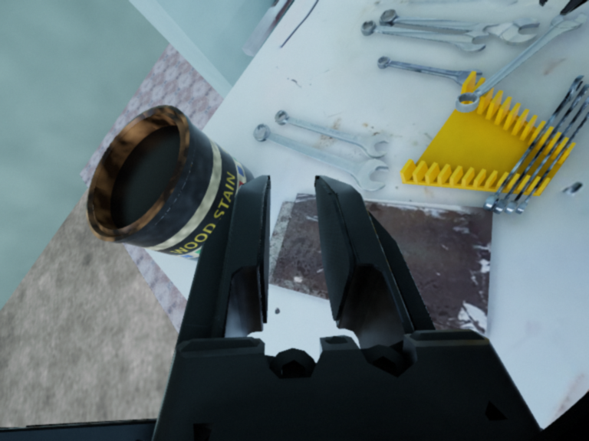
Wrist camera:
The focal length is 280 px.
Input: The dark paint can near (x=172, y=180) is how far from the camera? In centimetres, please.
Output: 25.1
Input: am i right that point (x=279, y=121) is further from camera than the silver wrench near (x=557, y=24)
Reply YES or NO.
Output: YES
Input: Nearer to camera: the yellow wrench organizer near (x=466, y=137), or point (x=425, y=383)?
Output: point (x=425, y=383)
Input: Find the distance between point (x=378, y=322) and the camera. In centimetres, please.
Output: 6.0
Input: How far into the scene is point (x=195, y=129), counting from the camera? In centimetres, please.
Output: 28.3
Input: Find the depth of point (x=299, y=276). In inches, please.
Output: 11.3
